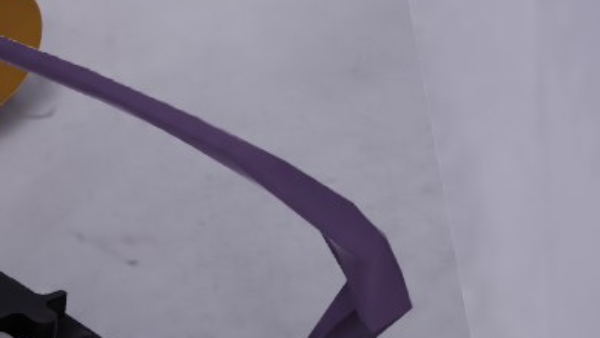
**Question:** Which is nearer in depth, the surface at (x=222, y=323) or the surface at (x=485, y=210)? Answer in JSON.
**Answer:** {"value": "surface at (x=485, y=210)"}

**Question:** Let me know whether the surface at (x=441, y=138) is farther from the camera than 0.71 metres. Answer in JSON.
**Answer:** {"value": false}

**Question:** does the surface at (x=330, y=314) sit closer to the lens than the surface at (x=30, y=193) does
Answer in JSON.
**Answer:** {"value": true}

